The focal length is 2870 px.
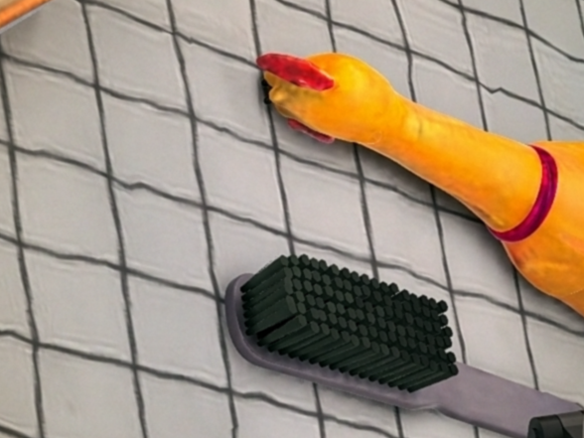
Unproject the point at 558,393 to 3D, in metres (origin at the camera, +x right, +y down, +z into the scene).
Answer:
(0.112, 0.074, 1.208)

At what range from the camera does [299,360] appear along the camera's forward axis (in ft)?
3.525

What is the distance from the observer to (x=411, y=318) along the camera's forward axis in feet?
3.591

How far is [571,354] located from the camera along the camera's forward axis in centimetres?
122.8

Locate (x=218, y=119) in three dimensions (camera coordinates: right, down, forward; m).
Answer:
(-0.029, -0.038, 1.111)

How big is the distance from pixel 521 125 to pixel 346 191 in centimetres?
15.2

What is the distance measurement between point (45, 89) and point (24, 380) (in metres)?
0.125

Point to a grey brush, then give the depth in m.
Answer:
[346,308], 1.076 m

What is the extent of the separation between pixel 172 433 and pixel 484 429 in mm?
185

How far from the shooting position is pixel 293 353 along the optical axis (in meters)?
1.069

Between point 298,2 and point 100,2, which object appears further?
point 298,2

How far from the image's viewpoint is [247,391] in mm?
1056

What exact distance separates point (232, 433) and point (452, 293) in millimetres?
172

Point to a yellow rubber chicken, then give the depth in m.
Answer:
(579, 214), 1.201 m

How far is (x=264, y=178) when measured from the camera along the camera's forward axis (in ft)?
3.670

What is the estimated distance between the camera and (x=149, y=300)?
103.6 centimetres

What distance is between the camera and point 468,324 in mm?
1178

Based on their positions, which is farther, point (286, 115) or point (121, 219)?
point (286, 115)

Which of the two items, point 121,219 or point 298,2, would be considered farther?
point 298,2
